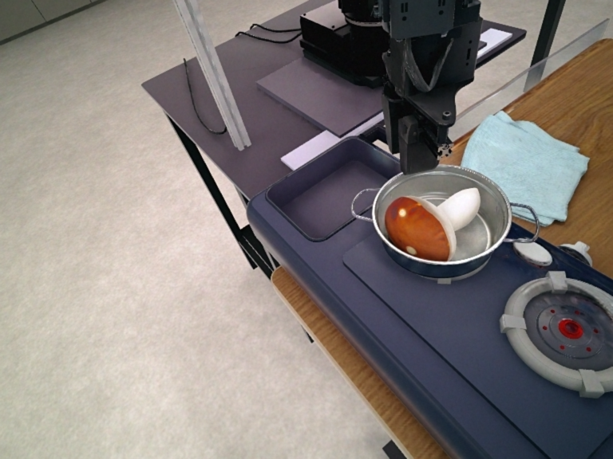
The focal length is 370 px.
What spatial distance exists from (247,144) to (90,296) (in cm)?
108.7

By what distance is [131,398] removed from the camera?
1.04 metres

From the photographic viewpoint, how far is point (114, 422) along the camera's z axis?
1.01 m

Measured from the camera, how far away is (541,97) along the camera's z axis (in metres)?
0.48

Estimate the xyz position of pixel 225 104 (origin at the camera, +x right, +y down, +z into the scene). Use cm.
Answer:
(-10.7, -16.4, 48.4)

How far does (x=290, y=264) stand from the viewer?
1.132 feet

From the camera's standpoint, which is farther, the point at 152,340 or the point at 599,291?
the point at 152,340

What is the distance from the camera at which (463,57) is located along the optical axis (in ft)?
0.75

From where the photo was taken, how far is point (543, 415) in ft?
0.73

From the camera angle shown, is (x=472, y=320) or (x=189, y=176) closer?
(x=472, y=320)

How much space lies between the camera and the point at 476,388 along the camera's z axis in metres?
0.24

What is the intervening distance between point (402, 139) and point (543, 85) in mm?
360

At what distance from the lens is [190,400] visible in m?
1.01

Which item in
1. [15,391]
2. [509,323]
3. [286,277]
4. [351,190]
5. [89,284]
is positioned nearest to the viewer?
[509,323]

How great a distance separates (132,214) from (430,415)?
154.0 cm

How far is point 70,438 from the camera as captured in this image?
1.00 meters

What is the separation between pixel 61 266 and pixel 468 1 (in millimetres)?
1640

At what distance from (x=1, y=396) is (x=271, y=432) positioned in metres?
0.87

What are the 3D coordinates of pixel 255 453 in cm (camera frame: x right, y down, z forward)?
(-12.5, 54.5, 89.4)

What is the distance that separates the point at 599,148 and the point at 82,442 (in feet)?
4.20

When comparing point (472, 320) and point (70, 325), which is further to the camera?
point (70, 325)

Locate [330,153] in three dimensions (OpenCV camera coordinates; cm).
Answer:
(2.7, -8.7, 42.2)

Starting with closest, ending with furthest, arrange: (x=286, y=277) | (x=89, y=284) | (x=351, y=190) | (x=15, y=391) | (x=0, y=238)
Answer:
(x=286, y=277)
(x=351, y=190)
(x=15, y=391)
(x=89, y=284)
(x=0, y=238)
